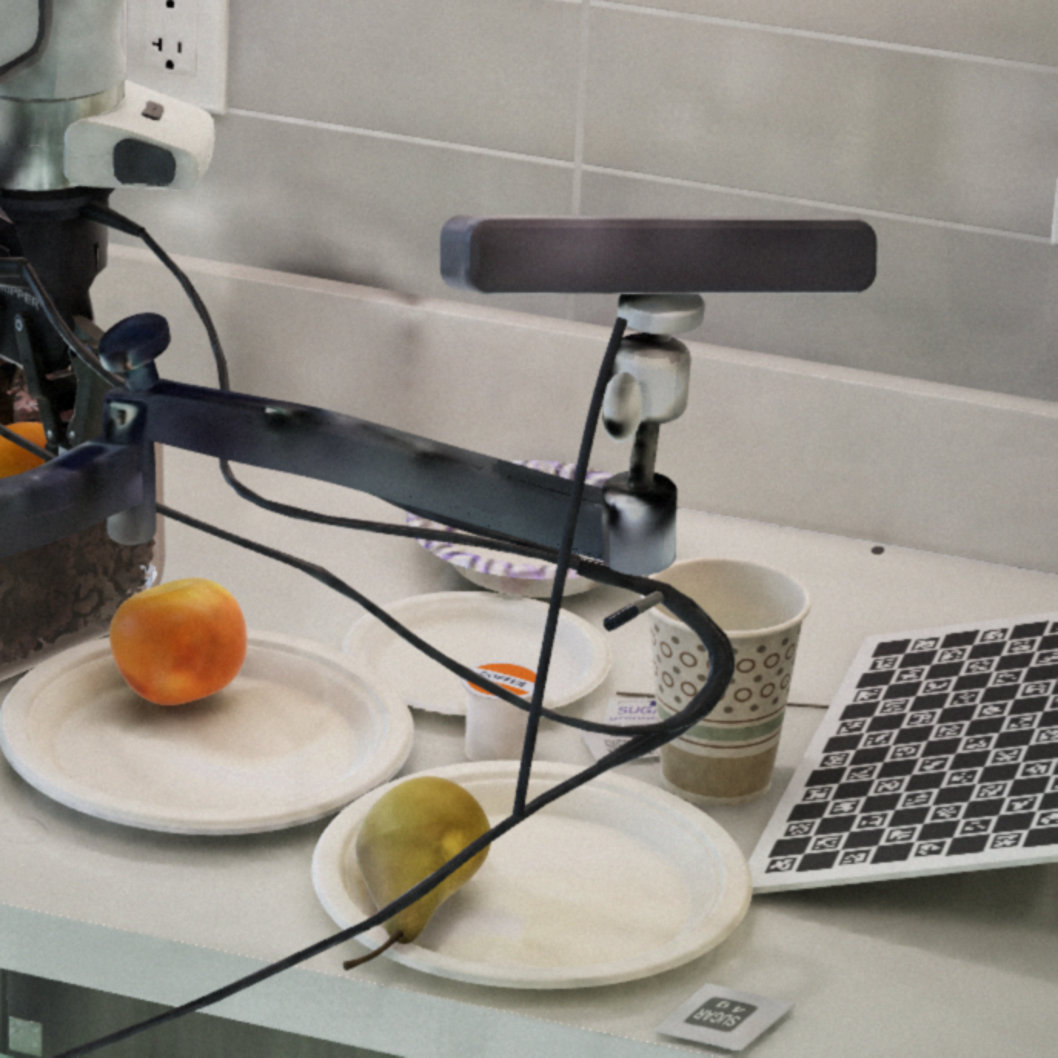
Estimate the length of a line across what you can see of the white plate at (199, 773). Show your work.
True size ≈ 22.2 cm
Opposite edges: (1, 744), (412, 717)
Size in pixels = √((412 - 1)² + (744 - 717)²) = 412 px
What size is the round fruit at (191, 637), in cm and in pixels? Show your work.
True size ≈ 7.4 cm
Opposite edges: (115, 663), (244, 620)
Size in pixels = √((244 - 115)² + (663 - 620)²) = 136 px
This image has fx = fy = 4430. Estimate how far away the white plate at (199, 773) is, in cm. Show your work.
Depth = focal length · true size / size in pixels = 4430 · 22.2 / 412 = 238.7 cm
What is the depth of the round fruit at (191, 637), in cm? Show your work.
Depth = focal length · true size / size in pixels = 4430 · 7.4 / 136 = 241.0 cm
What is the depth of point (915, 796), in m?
2.300
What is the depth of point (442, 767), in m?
2.342
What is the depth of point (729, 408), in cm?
264.2
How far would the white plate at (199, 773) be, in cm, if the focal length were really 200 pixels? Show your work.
Depth = focal length · true size / size in pixels = 200 · 22.2 / 412 = 10.8 cm
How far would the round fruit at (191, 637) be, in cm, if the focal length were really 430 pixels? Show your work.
Depth = focal length · true size / size in pixels = 430 · 7.4 / 136 = 23.4 cm
